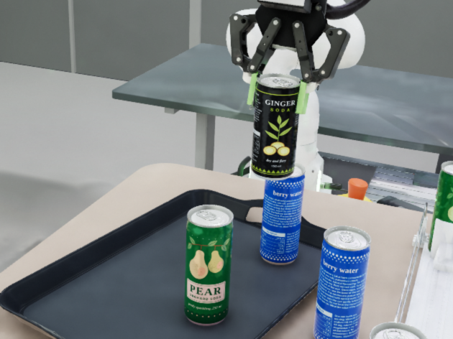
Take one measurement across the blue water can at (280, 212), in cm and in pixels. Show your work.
True span ~ 5.1 cm
Endpoints: (262, 211), (301, 214)
Apparent span = sqrt((301 - 262)**2 + (214 - 211)**2) = 39 px
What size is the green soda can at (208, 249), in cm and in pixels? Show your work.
True span ~ 13.8 cm
Endpoints: (205, 326), (210, 204)
Apparent span = sqrt((210 - 205)**2 + (326 - 204)**2) = 122 px
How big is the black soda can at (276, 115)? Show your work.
True span ~ 12.6 cm
Endpoints: (272, 180), (279, 73)
Apparent span = sqrt((279 - 272)**2 + (180 - 73)**2) = 107 px
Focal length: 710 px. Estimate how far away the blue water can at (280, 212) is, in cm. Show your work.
Distance from the camera = focal length * true span / apparent span = 710 * 5.1 / 39 = 92.8 cm
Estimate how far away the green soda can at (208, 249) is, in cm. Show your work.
Distance from the camera = focal length * true span / apparent span = 710 * 13.8 / 122 = 80.3 cm
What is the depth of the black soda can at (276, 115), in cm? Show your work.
Distance from the camera = focal length * true span / apparent span = 710 * 12.6 / 107 = 83.6 cm
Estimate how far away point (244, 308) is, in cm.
85.4
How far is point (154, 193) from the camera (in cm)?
114.0
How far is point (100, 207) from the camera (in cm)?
108.0
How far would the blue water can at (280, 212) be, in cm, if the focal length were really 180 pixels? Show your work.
Distance from the camera = focal length * true span / apparent span = 180 * 5.1 / 39 = 23.5 cm
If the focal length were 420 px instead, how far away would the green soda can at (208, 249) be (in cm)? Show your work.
Distance from the camera = focal length * true span / apparent span = 420 * 13.8 / 122 = 47.5 cm
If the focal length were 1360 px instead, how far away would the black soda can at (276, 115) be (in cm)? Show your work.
Distance from the camera = focal length * true span / apparent span = 1360 * 12.6 / 107 = 160.1 cm
